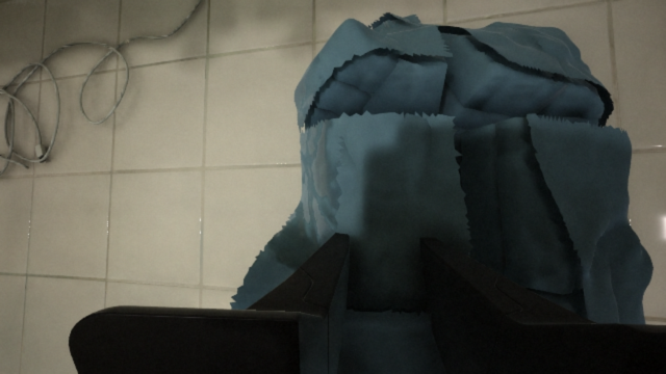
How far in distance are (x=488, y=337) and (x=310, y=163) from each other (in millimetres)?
89

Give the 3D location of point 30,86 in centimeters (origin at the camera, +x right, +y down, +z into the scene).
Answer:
(-35.6, -11.8, 35.6)

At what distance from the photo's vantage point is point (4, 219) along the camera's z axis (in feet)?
1.148

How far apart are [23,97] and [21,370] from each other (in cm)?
30.9

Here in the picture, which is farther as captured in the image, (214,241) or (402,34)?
(214,241)

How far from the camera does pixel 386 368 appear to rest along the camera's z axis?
0.087 meters

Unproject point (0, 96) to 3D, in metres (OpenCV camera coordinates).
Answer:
(-0.404, -0.111, 0.367)

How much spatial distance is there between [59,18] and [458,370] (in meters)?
0.507

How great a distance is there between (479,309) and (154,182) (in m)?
0.320

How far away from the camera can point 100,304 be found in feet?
1.013

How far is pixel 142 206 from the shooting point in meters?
0.305

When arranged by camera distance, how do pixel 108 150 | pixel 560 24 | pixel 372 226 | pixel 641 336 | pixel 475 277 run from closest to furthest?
pixel 641 336 → pixel 475 277 → pixel 372 226 → pixel 560 24 → pixel 108 150

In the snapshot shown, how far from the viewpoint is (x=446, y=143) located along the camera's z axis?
111 mm

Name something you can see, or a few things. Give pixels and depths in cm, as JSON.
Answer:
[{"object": "cable", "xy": [42, 157], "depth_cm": 33.5}]

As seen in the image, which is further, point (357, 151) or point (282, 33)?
point (282, 33)

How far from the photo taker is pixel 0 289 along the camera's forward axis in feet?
1.127

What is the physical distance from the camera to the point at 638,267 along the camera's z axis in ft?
0.436

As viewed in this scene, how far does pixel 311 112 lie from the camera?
0.137 m
